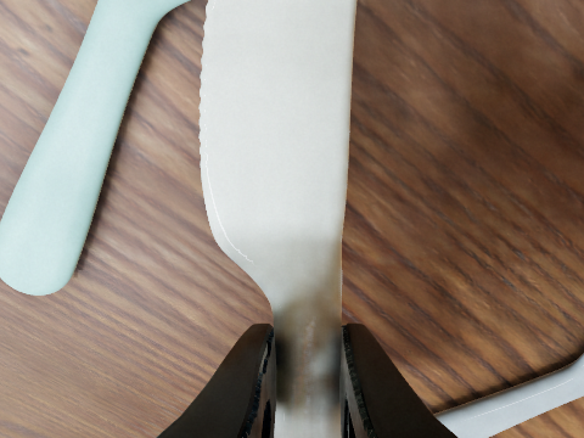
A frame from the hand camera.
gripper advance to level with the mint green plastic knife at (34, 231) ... 4.3 cm.
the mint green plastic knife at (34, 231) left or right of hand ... Left.
